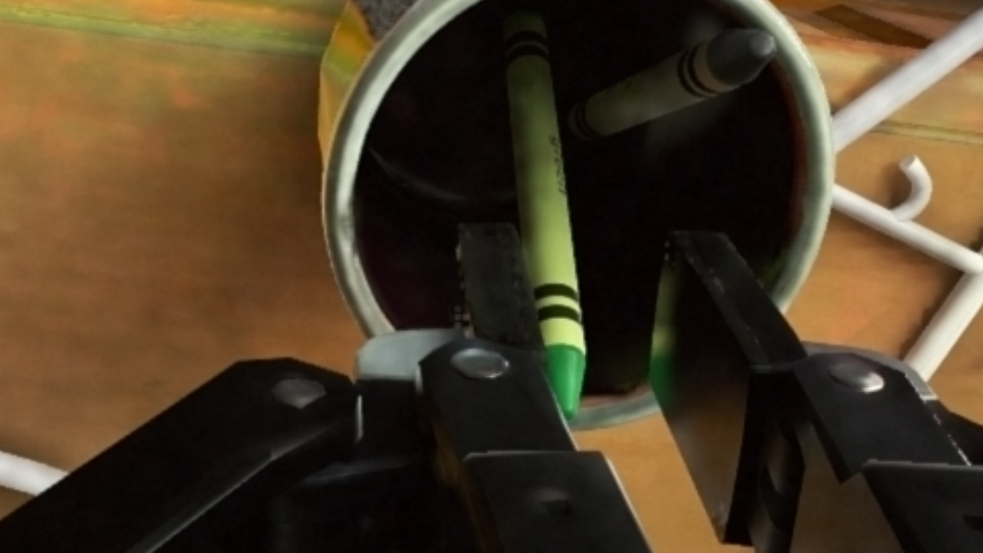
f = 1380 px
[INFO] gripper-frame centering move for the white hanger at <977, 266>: 10.9 centimeters to the right, 4.5 centimeters down
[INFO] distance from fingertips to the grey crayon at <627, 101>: 7.2 centimeters
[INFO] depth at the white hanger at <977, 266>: 29.9 centimeters
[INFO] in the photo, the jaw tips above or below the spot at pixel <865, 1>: below
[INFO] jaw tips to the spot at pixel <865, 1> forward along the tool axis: 34.3 centimeters
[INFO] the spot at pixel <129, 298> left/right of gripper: left
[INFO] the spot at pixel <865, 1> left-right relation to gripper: right
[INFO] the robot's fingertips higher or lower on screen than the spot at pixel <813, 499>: higher
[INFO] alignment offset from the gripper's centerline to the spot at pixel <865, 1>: 16.4 centimeters to the right, 3.6 centimeters down
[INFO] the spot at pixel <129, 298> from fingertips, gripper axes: 7.3 centimeters to the left, 4.8 centimeters down, 10.7 centimeters forward
